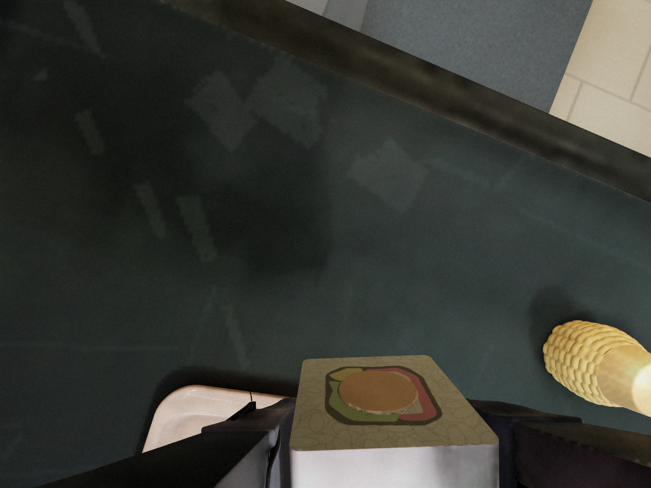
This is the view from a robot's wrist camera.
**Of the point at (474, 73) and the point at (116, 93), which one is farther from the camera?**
Farther: the point at (474, 73)

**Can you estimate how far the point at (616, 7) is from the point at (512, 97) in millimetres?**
It's about 438 millimetres.

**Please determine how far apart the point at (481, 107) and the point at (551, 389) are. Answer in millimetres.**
Best guess: 150 millimetres.

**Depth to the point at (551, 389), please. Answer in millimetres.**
Close to 155 millimetres.

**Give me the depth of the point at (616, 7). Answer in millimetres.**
933 millimetres from the camera.

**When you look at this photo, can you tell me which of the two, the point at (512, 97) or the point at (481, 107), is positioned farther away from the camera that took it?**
The point at (512, 97) is more distant.

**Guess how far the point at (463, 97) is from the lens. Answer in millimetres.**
Maybe 150 millimetres.

